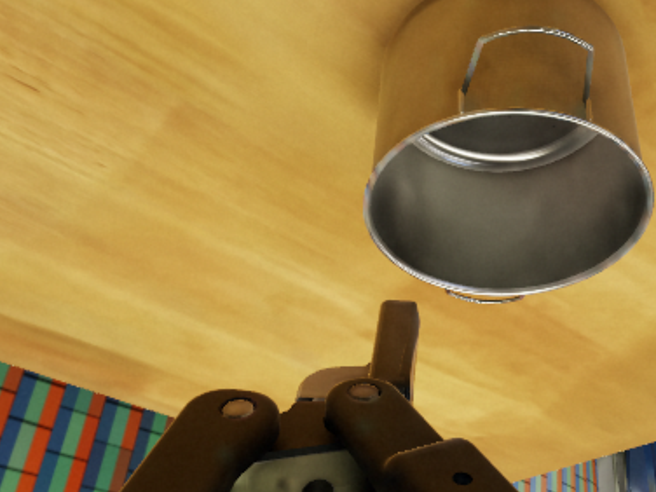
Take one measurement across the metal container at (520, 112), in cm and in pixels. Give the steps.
Physical size ≈ 8.3 cm
Opposite edges: (373, 164), (632, 109)
Size in the image = √((632 - 373)² + (164 - 109)²) = 265 px
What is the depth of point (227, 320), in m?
0.452
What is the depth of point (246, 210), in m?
0.363
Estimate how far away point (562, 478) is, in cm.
121.6
